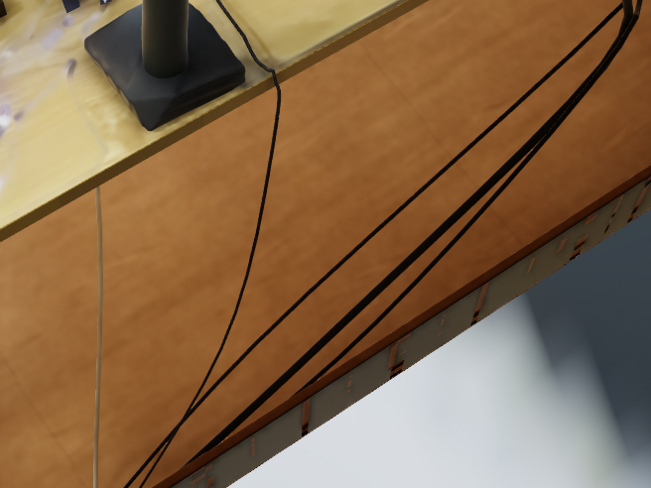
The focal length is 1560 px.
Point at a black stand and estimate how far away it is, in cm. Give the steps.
Pixel: (173, 67)
Edge pixels: (105, 78), (206, 19)
Span in the image = √((206 − 105)² + (78 − 19)²) = 117 px
True span ≈ 8.5 cm
Depth = focal length × true span / span in the image = 1560 × 8.5 / 117 = 113.3 cm
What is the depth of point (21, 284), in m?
1.923
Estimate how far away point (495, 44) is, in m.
2.109
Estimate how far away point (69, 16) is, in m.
1.153
